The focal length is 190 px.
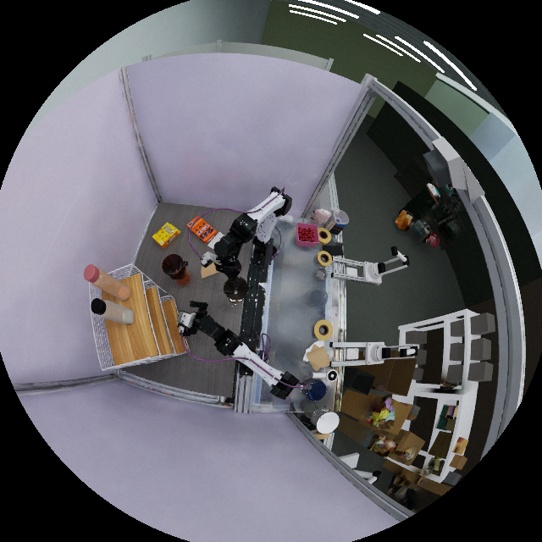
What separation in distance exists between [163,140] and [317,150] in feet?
2.583

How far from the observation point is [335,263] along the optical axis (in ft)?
4.006

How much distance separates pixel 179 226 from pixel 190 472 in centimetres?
120.9

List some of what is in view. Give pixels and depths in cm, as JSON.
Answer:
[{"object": "pink bin", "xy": [306, 237], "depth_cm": 117.3}, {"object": "clear bottle", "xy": [119, 317], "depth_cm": 42.9}]

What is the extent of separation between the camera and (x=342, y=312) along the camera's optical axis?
1107mm

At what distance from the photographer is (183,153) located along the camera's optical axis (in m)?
0.842

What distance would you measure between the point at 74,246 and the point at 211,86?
842 mm

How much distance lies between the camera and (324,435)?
0.646 metres

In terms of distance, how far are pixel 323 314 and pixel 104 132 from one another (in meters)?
1.451

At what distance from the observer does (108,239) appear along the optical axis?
0.724m

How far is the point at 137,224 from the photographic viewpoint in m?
0.985

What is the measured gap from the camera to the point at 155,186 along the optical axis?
1.033 meters

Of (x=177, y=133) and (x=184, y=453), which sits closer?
(x=184, y=453)

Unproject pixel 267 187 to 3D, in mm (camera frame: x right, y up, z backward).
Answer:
(-23, 494, -1083)

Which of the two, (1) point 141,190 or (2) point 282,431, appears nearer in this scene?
(2) point 282,431

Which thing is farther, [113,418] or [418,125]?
[113,418]

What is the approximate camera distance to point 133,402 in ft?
1.888

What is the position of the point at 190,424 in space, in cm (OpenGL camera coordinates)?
(-32.1, -61.1, -55.7)
